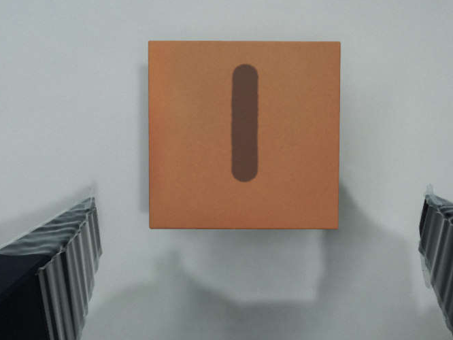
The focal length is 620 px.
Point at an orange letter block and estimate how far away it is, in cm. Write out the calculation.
Location: (277, 172)
Edges: (149, 134), (339, 134)
Size in pixels = 339 - 149 = 190 px
Real size ~ 5.0 cm
Depth = focal length * real size / size in pixels = 620 * 5.0 / 190 = 16.3 cm
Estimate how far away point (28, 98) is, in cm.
21.1
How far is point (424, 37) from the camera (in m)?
0.21
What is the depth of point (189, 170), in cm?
16.4
